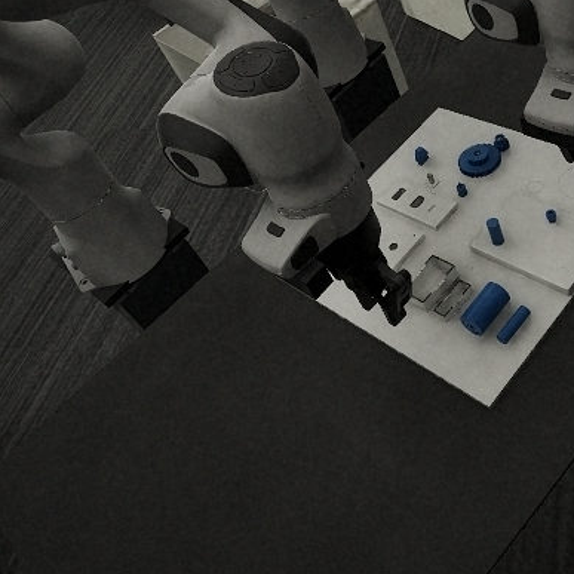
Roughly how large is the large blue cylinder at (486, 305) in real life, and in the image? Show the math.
Actual size ≈ 6.5 cm
Edge pixels: (468, 329), (502, 286)
Apparent size = √((502 − 468)² + (329 − 286)²) = 55 px
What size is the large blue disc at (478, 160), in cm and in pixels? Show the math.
Actual size ≈ 6.3 cm
Edge pixels: (458, 160), (501, 160)
Apparent size = 501 − 458 = 43 px
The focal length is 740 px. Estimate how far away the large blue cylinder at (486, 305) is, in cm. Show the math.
Depth = focal length × actual size / apparent size = 740 × 6.5 / 55 = 87.5 cm
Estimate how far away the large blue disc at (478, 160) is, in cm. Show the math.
Depth = focal length × actual size / apparent size = 740 × 6.3 / 43 = 108.4 cm
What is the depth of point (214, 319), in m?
1.047
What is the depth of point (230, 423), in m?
0.917
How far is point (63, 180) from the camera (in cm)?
102.7
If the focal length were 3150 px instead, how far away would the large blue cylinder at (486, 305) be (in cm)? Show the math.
Depth = focal length × actual size / apparent size = 3150 × 6.5 / 55 = 372.3 cm
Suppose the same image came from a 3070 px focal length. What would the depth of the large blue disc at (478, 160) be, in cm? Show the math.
Depth = focal length × actual size / apparent size = 3070 × 6.3 / 43 = 449.8 cm
